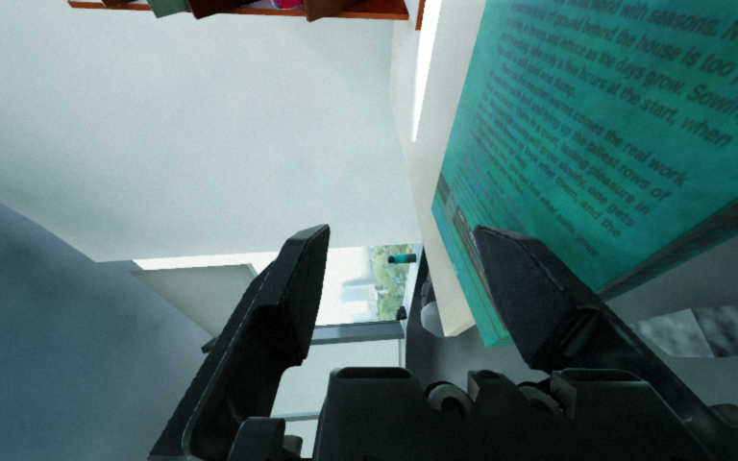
Between the point at <709, 284> and the point at <213, 224>, the greater distance from the camera belongs to the point at <213, 224>.
Looking through the camera, the point at <458, 259> is about 230 mm away.
The depth of the point at <673, 335> is 547 mm.
Along the optical axis, the point at <304, 50> is offset behind the point at <424, 127> by 446 mm.
The point at <261, 60> lies at roughly 891 mm from the camera.
